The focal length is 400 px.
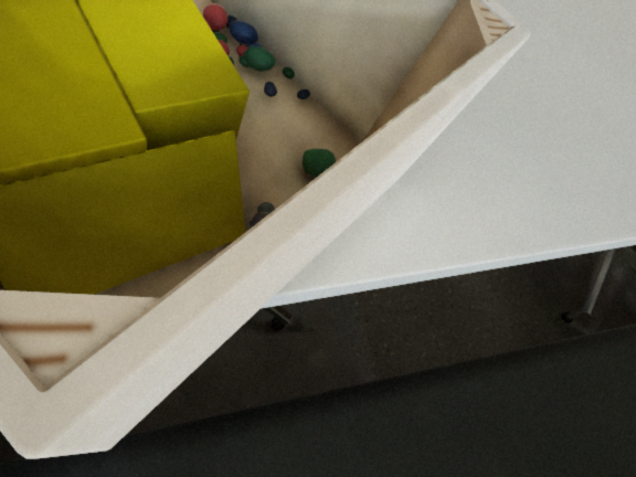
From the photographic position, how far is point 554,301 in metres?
1.218

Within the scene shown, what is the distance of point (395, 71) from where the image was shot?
12.2cm

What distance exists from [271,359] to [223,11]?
0.773 meters

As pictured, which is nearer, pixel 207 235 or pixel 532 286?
pixel 207 235

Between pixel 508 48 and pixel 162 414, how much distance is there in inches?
31.34

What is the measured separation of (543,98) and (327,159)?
0.157 metres

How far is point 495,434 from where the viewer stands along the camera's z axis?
40.5cm

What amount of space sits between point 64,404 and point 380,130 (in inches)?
2.13

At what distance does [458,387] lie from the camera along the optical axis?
0.415 metres

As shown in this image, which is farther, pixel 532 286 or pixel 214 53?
pixel 532 286

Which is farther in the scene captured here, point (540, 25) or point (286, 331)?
point (286, 331)

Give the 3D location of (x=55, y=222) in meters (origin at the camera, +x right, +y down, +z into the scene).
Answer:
(-0.054, -0.003, 0.078)

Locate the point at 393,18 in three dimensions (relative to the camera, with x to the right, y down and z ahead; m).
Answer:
(0.021, -0.062, 0.113)

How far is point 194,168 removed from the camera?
9.3 centimetres

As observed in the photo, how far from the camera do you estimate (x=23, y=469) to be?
0.265m

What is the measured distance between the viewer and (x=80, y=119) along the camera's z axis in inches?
3.07

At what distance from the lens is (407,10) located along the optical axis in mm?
110
